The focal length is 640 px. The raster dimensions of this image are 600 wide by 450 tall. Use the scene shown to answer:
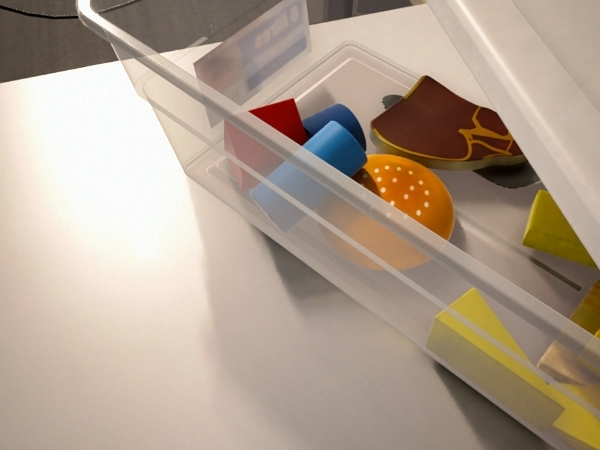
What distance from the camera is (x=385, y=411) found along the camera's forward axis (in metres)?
0.285

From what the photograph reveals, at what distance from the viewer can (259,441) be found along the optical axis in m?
0.278

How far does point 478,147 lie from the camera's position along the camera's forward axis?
0.357 m

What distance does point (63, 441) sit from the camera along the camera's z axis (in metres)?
0.278

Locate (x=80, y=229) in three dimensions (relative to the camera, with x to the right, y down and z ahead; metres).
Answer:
(-0.119, 0.002, 0.345)

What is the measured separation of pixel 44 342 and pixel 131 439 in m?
0.067

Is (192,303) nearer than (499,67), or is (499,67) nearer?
(499,67)

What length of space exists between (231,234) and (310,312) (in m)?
0.063

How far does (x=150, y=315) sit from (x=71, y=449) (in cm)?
7.0

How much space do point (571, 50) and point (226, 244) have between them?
0.187 metres

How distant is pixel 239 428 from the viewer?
281 mm

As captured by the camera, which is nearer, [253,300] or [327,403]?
[327,403]

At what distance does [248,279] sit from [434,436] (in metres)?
0.116

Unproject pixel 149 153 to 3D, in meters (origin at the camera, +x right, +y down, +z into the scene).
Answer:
(-0.089, -0.042, 0.377)

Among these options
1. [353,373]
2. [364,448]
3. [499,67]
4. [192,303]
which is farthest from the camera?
[192,303]

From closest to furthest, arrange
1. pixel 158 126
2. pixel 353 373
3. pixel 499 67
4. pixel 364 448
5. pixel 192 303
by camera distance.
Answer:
pixel 499 67, pixel 364 448, pixel 353 373, pixel 192 303, pixel 158 126

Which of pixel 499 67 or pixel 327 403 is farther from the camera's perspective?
pixel 327 403

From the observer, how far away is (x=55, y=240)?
13.41 inches

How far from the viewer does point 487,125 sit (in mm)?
366

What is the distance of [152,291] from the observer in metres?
0.322

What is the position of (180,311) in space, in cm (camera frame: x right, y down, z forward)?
(-5.9, 4.3, 31.5)

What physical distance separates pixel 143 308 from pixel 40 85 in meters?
0.186

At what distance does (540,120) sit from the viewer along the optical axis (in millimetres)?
216
